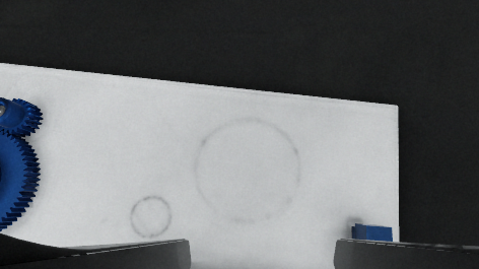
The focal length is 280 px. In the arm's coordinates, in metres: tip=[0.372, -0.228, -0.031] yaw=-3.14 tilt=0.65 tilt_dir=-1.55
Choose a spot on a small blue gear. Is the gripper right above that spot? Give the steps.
Small blue gear: at (18, 111)
Spot straight below the gripper: (259, 234)
Error right in the image ≈ -0.139 m
Error up in the image ≈ 0.068 m
Image right, in the arm's axes = (cos(yaw), sin(yaw)) = (cos(-3.14), sin(-3.14)) = (-1.000, -0.002)
Image up, in the arm's axes = (-sin(yaw), cos(yaw)) = (0.002, -1.000)
Move = error right × image right + error up × image up = -0.139 × (-1.000, -0.002) + 0.068 × (0.002, -1.000) = (0.139, -0.068) m
New position = tip + move = (0.372, -0.228) + (0.139, -0.068) = (0.511, -0.296) m
Length of the move = √(0.139² + (-0.068)²) = 0.155 m
Lined up (within 0.02 m)? 0.155 ≥ 0.02, so no
